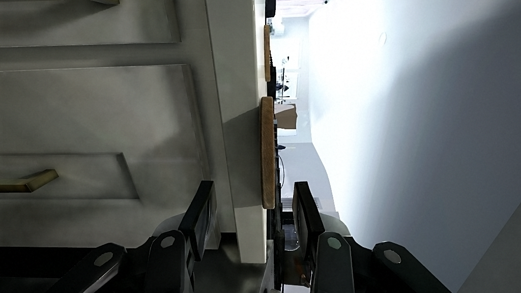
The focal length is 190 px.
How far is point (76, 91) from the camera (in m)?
0.16
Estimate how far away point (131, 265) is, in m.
0.07
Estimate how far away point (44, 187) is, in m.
0.22
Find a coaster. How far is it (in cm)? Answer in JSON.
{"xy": [268, 157], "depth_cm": 12.6}
